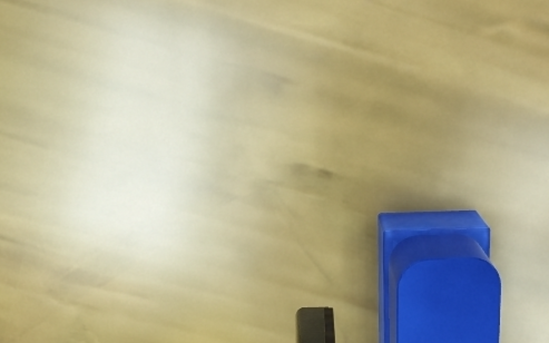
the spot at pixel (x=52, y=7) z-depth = 232 millimeters.
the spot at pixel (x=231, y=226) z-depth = 244 millimeters.
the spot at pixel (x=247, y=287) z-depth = 248 millimeters.
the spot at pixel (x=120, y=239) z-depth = 246 millimeters.
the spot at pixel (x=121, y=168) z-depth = 241 millimeters.
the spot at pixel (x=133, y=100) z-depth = 236 millimeters.
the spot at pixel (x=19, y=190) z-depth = 244 millimeters.
